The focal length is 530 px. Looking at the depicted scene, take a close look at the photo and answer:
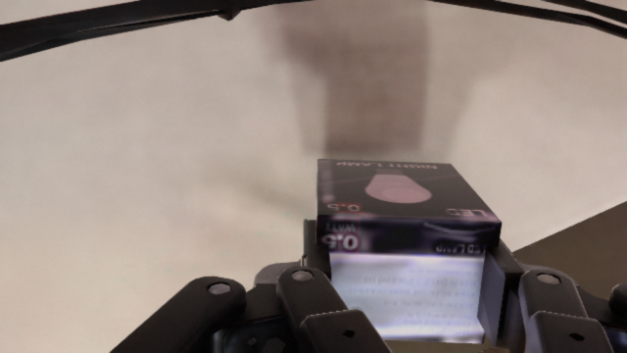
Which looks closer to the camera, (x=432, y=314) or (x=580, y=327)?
(x=580, y=327)

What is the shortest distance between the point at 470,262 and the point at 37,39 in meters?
0.116

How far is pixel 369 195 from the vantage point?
159mm

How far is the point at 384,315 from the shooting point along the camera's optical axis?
15.1 centimetres

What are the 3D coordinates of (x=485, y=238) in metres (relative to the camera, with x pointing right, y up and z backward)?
(0.046, -0.017, -0.144)

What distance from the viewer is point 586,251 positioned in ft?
2.081

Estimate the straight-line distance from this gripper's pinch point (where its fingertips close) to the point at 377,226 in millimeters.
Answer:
29

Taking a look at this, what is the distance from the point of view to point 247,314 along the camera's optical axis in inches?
4.58

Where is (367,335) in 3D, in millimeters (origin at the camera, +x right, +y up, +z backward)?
(9, -28, -92)

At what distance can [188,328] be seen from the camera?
100mm

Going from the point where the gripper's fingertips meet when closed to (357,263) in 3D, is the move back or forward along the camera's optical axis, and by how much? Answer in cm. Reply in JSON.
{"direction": "back", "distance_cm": 2.4}

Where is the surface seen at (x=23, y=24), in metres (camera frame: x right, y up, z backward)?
(-0.041, 0.021, -0.075)

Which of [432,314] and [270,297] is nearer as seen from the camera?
[270,297]

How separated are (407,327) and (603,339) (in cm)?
6.6

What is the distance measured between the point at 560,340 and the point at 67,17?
9.6 cm

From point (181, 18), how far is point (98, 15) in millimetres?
17

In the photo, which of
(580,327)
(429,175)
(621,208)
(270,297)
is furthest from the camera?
(621,208)

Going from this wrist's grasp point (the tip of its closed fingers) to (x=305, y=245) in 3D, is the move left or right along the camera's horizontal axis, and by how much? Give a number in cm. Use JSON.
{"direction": "left", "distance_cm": 2.7}

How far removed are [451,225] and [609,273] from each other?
0.540 meters

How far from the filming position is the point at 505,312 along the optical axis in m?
0.133

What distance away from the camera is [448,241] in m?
0.144

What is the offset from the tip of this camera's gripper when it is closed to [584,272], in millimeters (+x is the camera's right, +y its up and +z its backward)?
(283, -86, -435)

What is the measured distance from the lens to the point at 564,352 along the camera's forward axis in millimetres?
89

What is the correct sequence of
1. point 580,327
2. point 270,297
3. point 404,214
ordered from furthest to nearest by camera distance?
point 404,214 → point 270,297 → point 580,327

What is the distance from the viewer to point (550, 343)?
9.1cm

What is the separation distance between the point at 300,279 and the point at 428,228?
43 mm

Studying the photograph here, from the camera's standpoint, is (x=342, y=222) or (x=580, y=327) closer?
(x=580, y=327)
